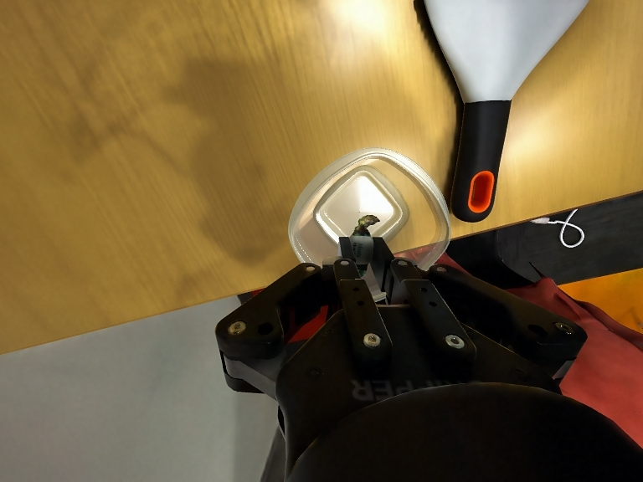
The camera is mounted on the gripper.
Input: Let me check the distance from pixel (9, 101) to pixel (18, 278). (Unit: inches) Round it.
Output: 8
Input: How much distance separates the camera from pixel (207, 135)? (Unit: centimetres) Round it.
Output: 23
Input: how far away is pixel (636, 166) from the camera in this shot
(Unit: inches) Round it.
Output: 9
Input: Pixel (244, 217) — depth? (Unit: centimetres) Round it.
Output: 26
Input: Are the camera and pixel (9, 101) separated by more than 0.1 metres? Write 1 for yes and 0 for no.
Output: 1
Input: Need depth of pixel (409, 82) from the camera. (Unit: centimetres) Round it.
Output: 21
